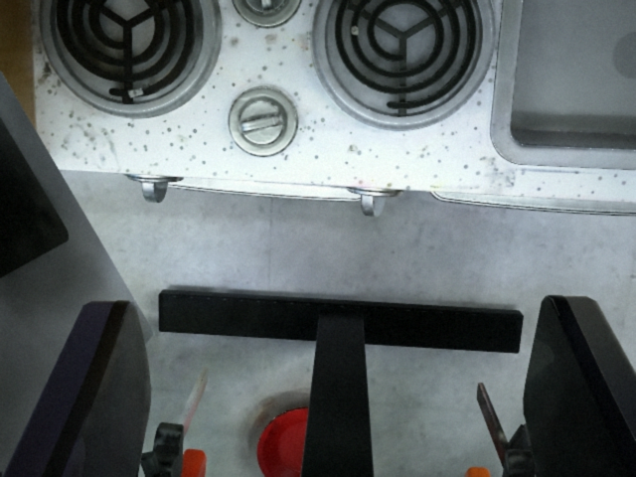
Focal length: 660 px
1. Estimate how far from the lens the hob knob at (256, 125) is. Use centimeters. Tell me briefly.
The hob knob at (256, 125) sits about 48.5 cm away.
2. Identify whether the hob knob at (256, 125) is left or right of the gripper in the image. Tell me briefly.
Going by the photo, left.
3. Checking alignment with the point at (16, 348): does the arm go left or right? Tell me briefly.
Left, no doubt.
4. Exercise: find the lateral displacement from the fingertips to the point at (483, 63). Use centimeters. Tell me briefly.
Roughly 11.7 cm right for the point at (483, 63).
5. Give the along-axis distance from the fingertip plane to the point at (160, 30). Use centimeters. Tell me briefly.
Something like 40.6 cm.
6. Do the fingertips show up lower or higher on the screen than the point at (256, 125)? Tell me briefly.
The fingertips are lower in the image.
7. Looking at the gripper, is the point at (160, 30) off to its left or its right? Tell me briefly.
Left, judging by the image.
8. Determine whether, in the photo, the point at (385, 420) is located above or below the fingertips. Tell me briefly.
In the photo, the point at (385, 420) is below the fingertips.
